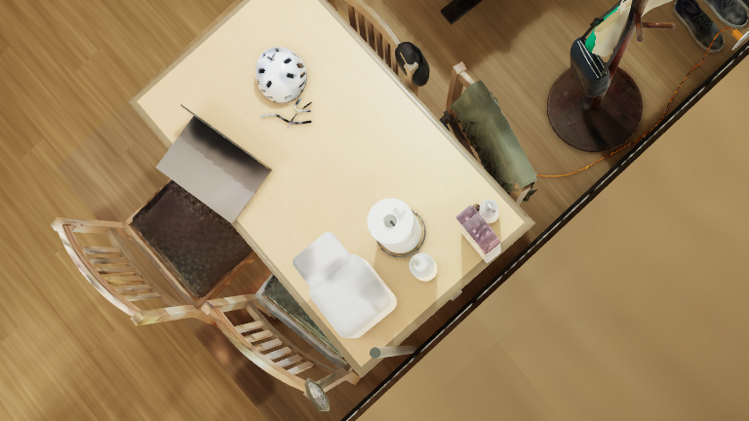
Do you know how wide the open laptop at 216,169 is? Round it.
Maybe 0.2 meters.
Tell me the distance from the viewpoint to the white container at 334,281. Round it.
2.7 meters or so.
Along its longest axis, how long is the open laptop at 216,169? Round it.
It's about 0.3 meters long.
